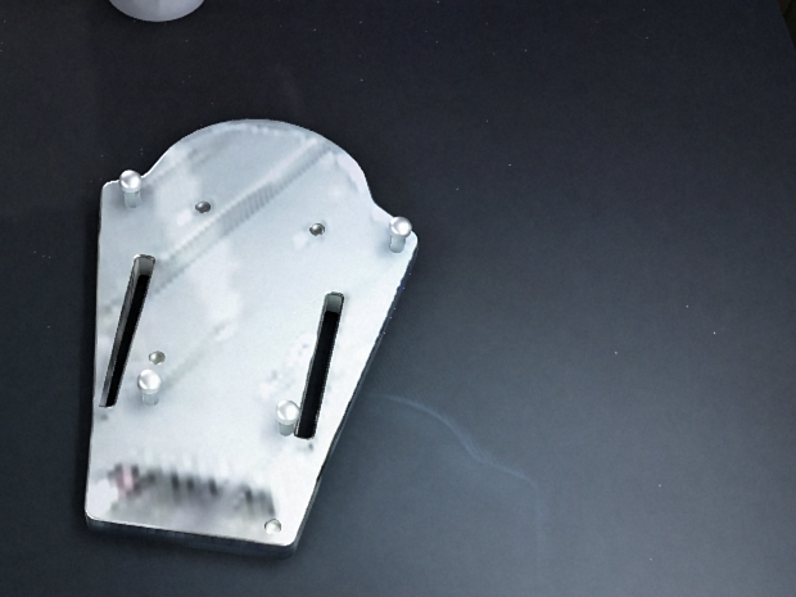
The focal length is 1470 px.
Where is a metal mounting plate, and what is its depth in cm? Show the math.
Position in the image: (290, 220)
Opposite edges: (96, 314), (375, 353)
Apparent size = √((375 - 96)² + (353 - 314)²) = 282 px
True size ≈ 15.9 cm
Depth = focal length × true size / apparent size = 1470 × 15.9 / 282 = 82.9 cm
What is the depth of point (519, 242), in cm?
90.2
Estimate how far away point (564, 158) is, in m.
0.94
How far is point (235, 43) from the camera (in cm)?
95.6
